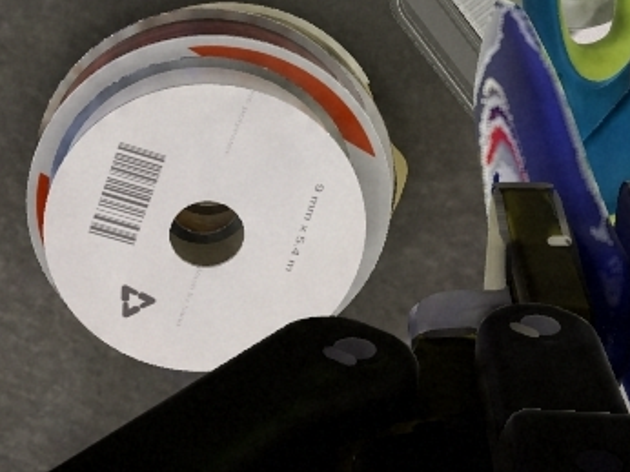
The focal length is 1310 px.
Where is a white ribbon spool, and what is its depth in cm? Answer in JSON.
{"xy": [213, 126], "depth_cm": 32.5}
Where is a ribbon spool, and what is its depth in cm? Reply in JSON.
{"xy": [130, 46], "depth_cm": 35.0}
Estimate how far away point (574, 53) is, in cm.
32.2
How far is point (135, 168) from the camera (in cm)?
32.7
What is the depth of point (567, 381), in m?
0.12
